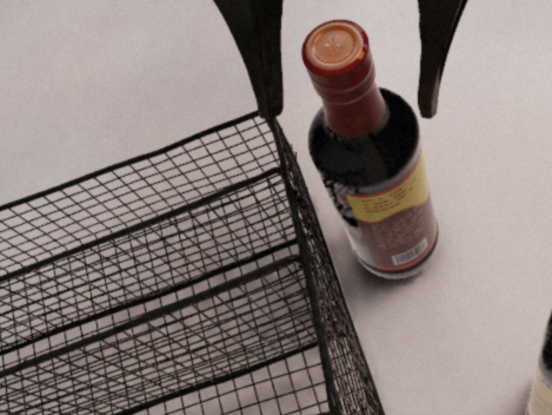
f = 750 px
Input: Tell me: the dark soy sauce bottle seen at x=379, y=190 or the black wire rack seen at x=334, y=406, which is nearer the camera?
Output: black wire rack
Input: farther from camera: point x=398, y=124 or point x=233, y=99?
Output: point x=233, y=99
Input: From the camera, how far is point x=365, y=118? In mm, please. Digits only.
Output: 373
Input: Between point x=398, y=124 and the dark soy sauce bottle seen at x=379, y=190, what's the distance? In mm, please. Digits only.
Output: 38
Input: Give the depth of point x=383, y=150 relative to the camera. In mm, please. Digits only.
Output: 392
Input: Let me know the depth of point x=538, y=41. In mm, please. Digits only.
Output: 594
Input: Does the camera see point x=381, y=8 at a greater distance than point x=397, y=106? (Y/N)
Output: Y.
